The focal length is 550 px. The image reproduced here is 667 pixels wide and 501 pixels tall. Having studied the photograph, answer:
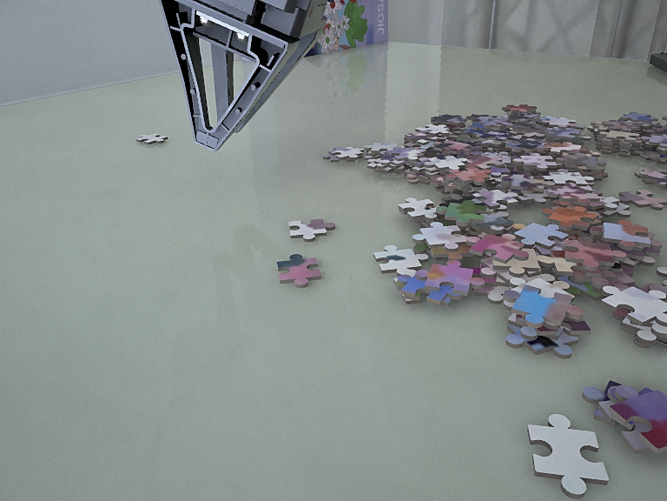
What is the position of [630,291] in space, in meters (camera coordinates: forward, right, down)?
(0.213, 0.115, 0.016)

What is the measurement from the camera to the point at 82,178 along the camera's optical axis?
0.372m

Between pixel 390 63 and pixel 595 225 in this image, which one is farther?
pixel 390 63

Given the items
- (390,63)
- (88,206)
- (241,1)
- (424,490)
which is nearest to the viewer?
(424,490)

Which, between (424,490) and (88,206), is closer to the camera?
(424,490)

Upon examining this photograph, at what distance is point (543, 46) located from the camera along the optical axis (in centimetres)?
97.5

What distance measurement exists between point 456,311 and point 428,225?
7.2 cm

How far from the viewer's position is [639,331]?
0.646ft

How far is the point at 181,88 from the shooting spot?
63.2cm

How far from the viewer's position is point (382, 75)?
66.2 cm

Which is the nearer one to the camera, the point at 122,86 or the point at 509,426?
the point at 509,426

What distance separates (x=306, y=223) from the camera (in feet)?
0.977

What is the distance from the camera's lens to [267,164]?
15.15 inches

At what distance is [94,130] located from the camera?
48.2 centimetres

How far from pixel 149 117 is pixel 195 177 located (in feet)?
0.606

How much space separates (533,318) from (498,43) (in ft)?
3.203

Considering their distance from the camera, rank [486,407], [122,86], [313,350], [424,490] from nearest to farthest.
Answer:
[424,490] < [486,407] < [313,350] < [122,86]

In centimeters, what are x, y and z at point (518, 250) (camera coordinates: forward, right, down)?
(23.8, 8.1, 0.0)

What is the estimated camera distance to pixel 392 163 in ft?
1.153

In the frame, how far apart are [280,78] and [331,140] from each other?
0.116 metres

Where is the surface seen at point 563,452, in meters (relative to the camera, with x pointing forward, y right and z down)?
(0.153, 0.064, 0.056)

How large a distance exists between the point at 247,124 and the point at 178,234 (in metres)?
0.216

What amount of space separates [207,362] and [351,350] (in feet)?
0.171
